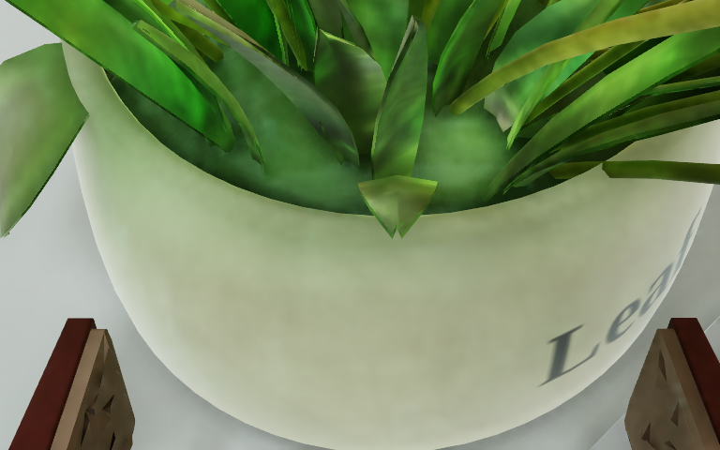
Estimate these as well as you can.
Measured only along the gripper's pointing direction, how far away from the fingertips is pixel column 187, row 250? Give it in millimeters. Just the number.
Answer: 5
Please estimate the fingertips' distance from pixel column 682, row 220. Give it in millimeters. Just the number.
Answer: 52
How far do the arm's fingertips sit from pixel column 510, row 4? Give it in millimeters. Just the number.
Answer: 56
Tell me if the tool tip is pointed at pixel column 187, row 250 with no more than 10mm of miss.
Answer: No.
